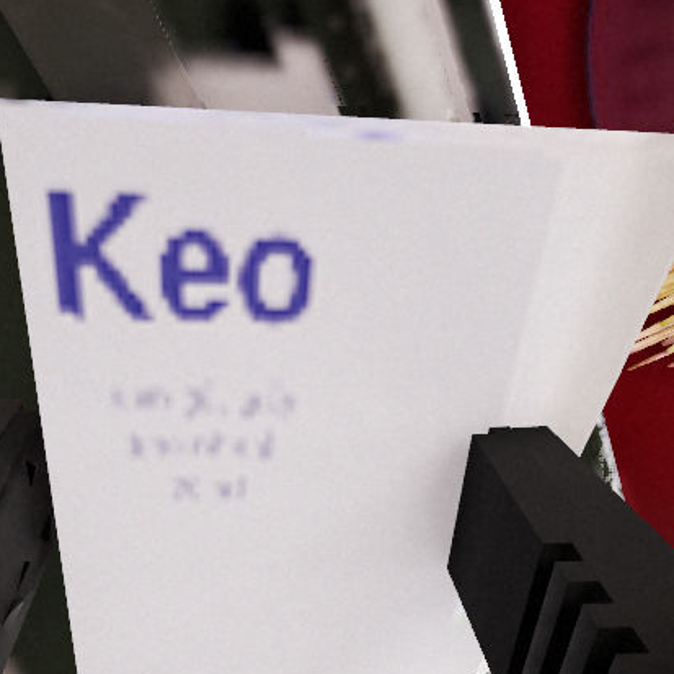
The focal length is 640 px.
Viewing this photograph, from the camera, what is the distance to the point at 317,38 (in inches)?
3.95

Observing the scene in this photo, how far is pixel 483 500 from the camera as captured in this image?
5.6cm

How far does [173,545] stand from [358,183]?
0.036 meters

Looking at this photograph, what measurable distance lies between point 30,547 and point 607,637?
47 mm

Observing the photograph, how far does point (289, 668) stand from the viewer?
0.217 ft

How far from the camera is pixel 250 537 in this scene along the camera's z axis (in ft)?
0.194

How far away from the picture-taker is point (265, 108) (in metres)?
0.103

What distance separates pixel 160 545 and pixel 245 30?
0.250ft

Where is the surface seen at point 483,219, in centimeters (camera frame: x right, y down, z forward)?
(1.1, -0.9, 5.5)

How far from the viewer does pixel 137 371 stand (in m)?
0.051

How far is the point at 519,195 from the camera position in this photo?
0.179ft

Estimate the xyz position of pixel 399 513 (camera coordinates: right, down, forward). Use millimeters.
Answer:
(6, 18, 62)

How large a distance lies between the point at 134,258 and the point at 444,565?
0.144 feet

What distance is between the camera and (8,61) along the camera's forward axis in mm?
96

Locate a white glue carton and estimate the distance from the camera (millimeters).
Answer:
(230,320), 52 millimeters
